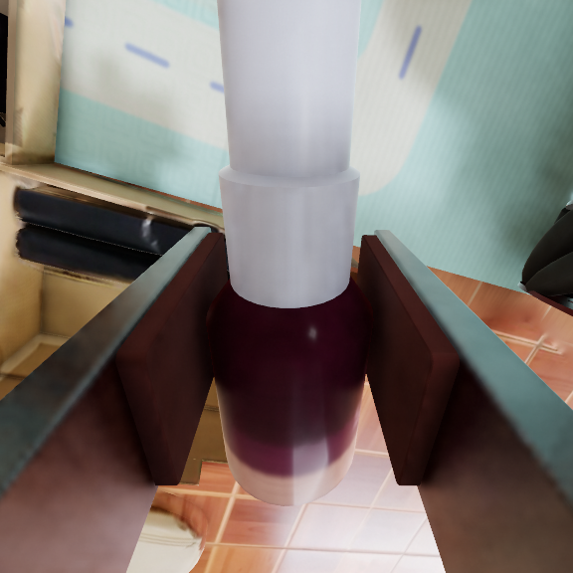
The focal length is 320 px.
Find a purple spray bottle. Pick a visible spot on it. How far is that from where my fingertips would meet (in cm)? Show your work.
Where the fingertips would meet: at (292, 279), depth ≈ 7.5 cm
Purple spray bottle: at (269, 372), depth ≈ 4.7 cm
Ahead = object depth - fingertip depth = 4.7 - 7.5 = -2.8 cm
Right of the fingertips ≈ -0.3 cm
Down from the fingertips ≈ 1.4 cm
Distance = sqrt(ahead^2 + right^2 + down^2) = sqrt((-2.8)^2 + (-0.3)^2 + 1.4^2) = 3.1 cm
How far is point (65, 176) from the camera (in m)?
0.21
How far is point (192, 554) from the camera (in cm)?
38.1
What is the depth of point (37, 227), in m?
0.24
